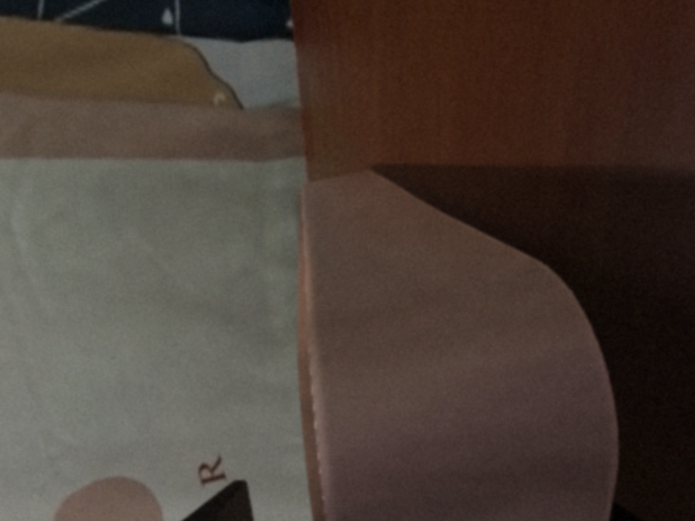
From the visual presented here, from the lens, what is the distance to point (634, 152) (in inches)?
4.30

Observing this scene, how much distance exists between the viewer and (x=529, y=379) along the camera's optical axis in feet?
0.202

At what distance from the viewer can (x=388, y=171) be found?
0.870 ft

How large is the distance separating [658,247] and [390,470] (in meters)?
0.089

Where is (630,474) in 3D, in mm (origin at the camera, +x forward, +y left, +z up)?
(121, -82, -62)

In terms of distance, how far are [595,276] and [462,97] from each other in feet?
0.302

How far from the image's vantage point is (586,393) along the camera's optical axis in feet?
0.197

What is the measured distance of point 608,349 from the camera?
4.88 inches

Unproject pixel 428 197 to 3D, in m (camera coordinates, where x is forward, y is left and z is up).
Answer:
(0.222, -0.041, 0.030)

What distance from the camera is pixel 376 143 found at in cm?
27.8

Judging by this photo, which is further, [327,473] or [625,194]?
[625,194]

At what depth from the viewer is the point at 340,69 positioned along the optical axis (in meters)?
0.324

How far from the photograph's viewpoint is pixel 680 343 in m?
0.102

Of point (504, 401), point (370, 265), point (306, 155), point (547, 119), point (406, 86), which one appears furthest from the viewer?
point (306, 155)

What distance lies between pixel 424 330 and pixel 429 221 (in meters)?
0.062

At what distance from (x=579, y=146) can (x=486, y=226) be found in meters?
0.055

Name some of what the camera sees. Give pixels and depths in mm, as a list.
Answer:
- long tray [479, 445]: 61 mm

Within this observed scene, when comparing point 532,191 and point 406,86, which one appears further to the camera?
point 406,86
